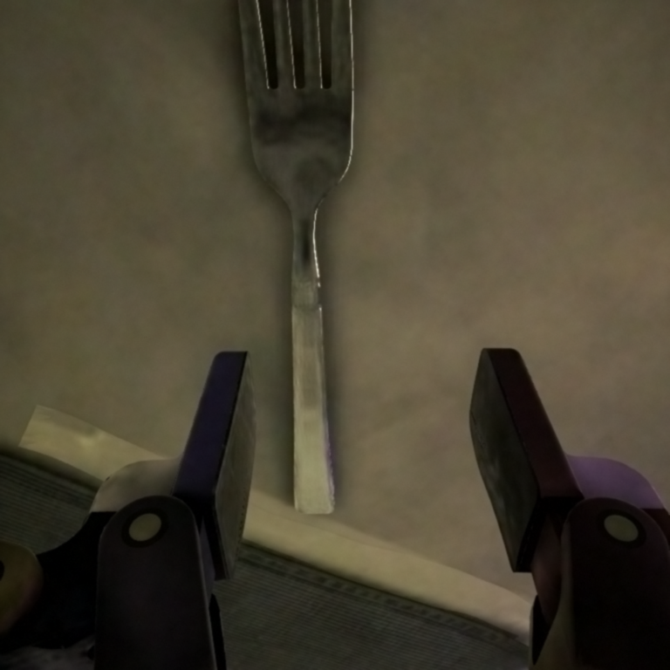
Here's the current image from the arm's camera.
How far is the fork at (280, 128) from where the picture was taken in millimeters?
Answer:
Around 130 millimetres.
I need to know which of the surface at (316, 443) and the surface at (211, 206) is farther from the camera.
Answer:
The surface at (316, 443).
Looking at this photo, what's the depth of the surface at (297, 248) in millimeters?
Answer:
Around 140 millimetres.
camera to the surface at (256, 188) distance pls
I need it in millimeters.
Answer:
Around 140 millimetres.
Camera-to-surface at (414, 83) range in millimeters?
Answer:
Around 126 millimetres.
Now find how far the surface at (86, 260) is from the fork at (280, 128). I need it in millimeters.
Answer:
Around 69 millimetres.
